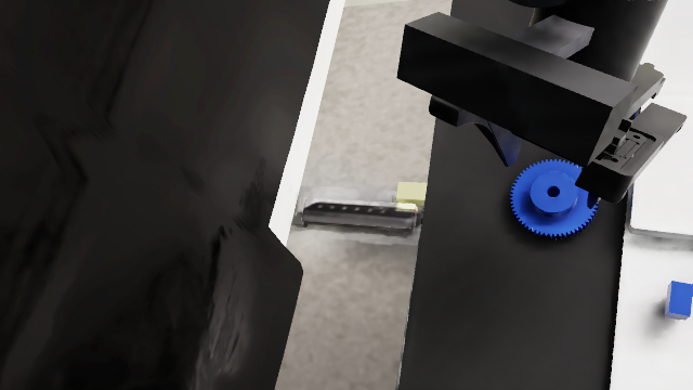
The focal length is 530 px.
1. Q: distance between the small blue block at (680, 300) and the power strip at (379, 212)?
1.148 m.
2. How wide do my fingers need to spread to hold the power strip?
0.078 m.
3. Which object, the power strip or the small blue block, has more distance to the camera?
The power strip.
